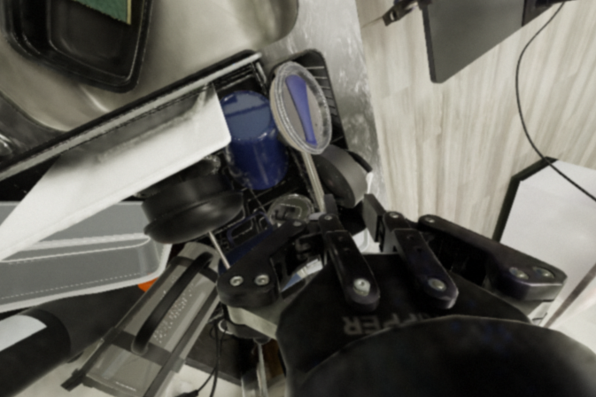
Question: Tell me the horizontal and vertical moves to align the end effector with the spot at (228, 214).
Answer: left 114 mm, down 30 mm

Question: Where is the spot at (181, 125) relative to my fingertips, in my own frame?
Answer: left 163 mm, up 55 mm, forward 79 mm

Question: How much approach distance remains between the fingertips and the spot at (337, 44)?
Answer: 268 mm

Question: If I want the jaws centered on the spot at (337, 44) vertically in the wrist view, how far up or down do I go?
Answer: up 163 mm

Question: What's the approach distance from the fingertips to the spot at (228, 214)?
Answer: 41 mm

